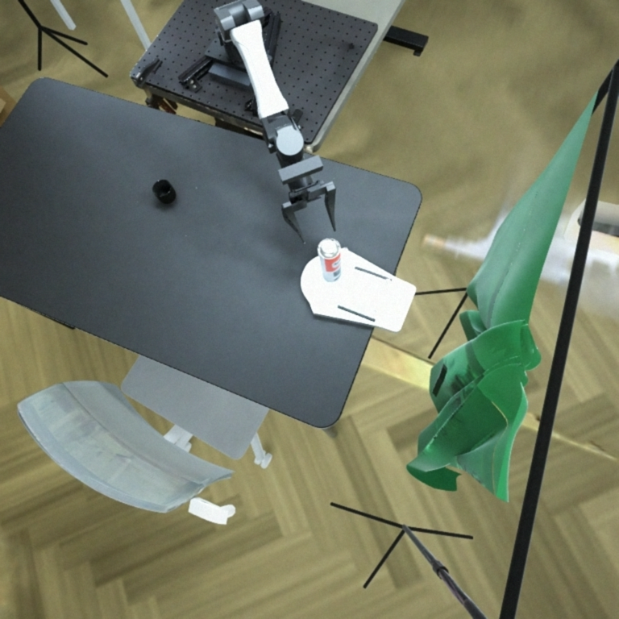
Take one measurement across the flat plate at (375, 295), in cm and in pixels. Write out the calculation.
Real size ≈ 27.5 cm
Edge pixels: (303, 270), (406, 311)
Size in pixels = √((406 - 303)² + (311 - 270)²) = 111 px
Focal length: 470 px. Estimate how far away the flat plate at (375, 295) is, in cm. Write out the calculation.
Depth = focal length · real size / size in pixels = 470 · 27.5 / 111 = 116.4 cm
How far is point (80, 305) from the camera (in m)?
1.23
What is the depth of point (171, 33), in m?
1.48
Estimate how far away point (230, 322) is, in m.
1.18
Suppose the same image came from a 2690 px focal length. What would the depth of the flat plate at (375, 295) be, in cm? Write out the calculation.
Depth = focal length · real size / size in pixels = 2690 · 27.5 / 111 = 666.4 cm
